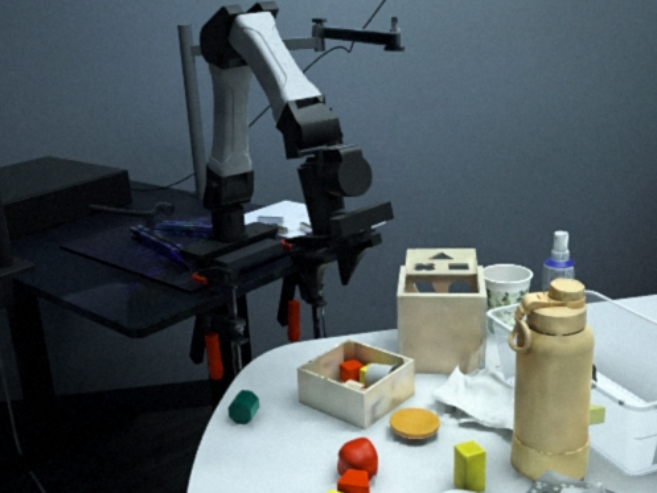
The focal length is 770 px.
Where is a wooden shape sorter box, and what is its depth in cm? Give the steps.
Pixel: (426, 329)
Edges: (396, 311), (486, 311)
Size in pixels = 486 − 396 = 90 px
Physical size ≈ 13.9 cm
Distance = focal length × physical size / size in pixels = 770 × 13.9 / 90 = 118.9 cm
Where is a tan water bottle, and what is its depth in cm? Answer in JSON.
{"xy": [557, 439], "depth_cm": 95.6}
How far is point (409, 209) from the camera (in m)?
2.44
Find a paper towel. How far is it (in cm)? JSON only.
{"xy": [460, 395], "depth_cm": 117.1}
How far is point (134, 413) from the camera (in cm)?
253.0
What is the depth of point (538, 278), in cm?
254.7
